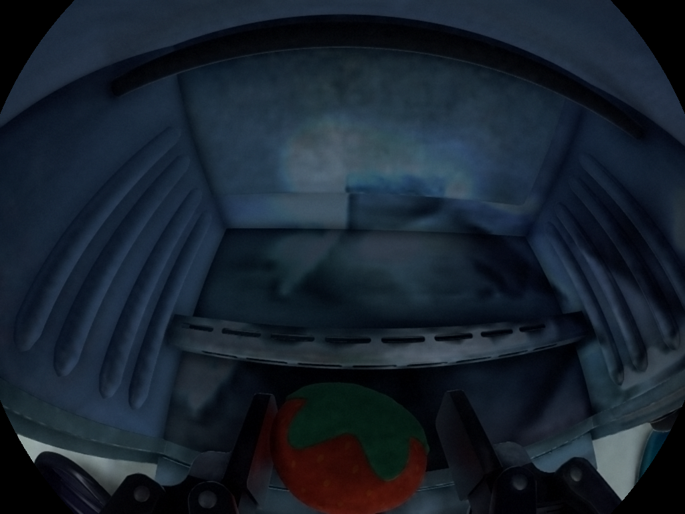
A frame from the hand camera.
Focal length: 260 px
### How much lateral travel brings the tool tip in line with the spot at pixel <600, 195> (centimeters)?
14.7 cm to the right, roughly.

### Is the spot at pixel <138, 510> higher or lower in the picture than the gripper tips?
In the picture, the spot at pixel <138, 510> appears lower than the gripper tips.

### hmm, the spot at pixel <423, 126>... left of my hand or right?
Pretty sure it's right.

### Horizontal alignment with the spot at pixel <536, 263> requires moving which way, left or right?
Right, no doubt.

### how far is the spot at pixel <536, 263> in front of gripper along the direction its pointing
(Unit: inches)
3.3 in ahead.

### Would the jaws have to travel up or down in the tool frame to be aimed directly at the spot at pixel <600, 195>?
Go up.

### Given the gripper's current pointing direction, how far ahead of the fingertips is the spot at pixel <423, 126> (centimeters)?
Approx. 6.7 cm.

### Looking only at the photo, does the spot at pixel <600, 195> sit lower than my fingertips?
No.

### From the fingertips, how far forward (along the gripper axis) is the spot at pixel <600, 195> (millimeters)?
About 32 mm.

